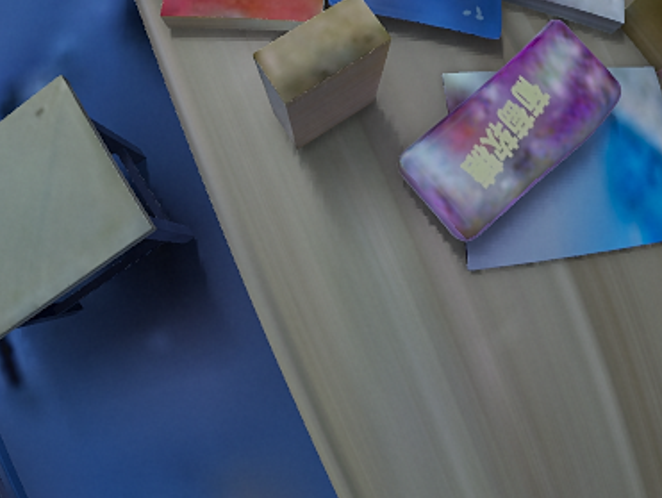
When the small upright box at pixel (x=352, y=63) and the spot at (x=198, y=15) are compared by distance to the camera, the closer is the small upright box at pixel (x=352, y=63).
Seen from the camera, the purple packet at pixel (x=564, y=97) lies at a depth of 18 inches.
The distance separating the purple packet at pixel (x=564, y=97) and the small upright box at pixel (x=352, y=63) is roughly 9 inches.
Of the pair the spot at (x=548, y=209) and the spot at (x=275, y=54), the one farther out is the spot at (x=548, y=209).
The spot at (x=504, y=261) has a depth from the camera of 20 inches.
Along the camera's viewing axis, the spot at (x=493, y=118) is 19 inches out.
